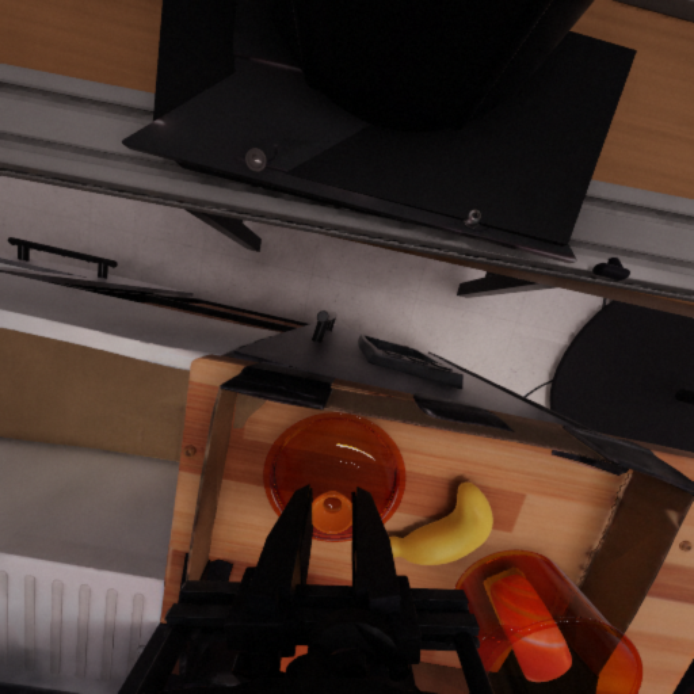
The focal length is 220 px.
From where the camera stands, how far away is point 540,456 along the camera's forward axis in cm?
14.1

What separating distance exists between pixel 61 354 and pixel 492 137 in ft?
1.25

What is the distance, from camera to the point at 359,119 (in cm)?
8.8

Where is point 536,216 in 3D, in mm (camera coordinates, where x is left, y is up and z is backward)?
(-79, 55, -94)

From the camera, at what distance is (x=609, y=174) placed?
0.12 m

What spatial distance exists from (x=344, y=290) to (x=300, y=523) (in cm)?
59.5

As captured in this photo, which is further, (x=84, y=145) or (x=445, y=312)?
(x=445, y=312)

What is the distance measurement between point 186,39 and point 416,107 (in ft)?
0.29

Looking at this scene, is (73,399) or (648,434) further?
(648,434)

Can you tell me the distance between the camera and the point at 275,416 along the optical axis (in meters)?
0.14

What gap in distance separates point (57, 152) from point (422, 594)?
247mm

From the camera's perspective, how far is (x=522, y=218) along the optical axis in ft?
0.31

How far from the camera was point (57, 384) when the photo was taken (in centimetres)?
23.0

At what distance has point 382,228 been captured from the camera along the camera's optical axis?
109 mm

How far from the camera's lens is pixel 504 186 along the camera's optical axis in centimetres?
9.2

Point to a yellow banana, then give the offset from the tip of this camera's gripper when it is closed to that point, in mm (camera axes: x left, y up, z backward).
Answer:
[414, 546], offset (-48, -41, -18)

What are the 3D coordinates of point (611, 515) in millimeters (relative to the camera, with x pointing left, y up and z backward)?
(-174, -111, -147)
